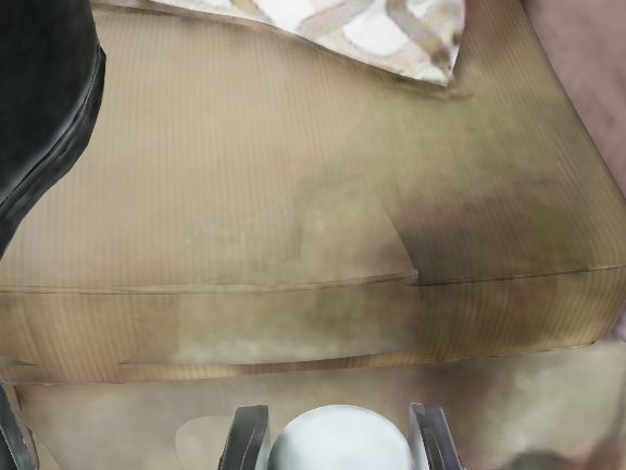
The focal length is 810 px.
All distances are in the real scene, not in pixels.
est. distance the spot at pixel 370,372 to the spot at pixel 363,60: 274 mm
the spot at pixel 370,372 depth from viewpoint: 703 mm
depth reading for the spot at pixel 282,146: 658 mm
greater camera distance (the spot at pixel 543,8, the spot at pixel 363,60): the spot at pixel 543,8
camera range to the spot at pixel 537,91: 747 mm
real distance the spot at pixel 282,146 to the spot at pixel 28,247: 210 mm
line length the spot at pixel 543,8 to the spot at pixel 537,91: 163 mm
